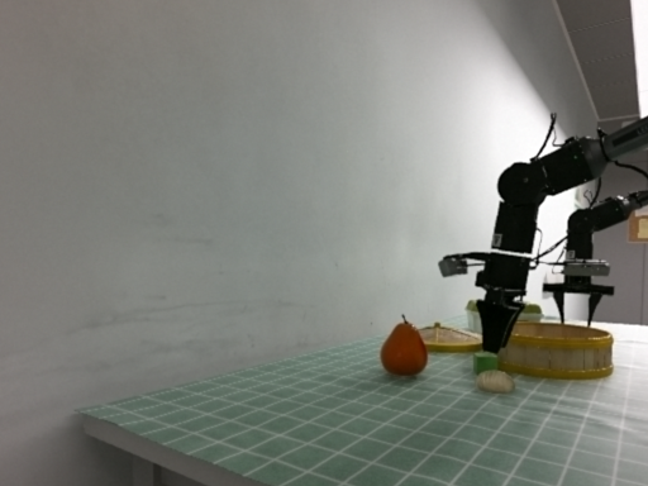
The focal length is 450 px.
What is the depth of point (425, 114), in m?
1.361
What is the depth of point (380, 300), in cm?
117.3
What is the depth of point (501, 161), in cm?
204.5
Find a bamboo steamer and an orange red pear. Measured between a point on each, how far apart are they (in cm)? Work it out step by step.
Bamboo steamer: at (556, 360), depth ≈ 72.9 cm
Orange red pear: at (400, 346), depth ≈ 71.1 cm
Difference in the image plane ≈ 25.5 cm
Depth difference = 72.9 − 71.1 = 1.8 cm
Straight-line distance = √(difference in the image plane² + depth difference²) = √(25.5² + 1.8²) = 25.6 cm
